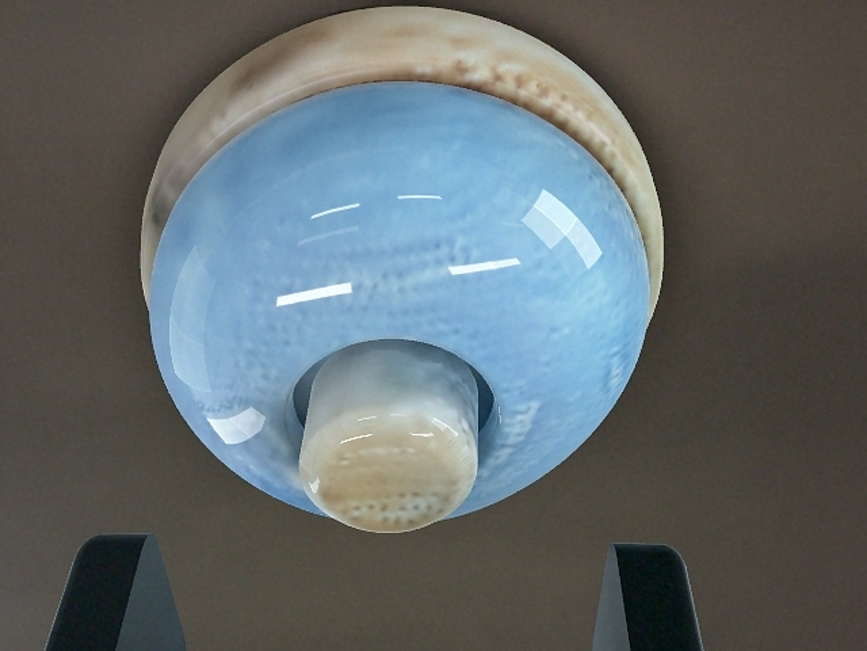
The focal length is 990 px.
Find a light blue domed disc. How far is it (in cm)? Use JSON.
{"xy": [370, 299], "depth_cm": 9.7}
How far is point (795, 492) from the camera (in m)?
0.165
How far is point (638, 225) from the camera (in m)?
0.117
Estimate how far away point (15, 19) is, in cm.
11.5
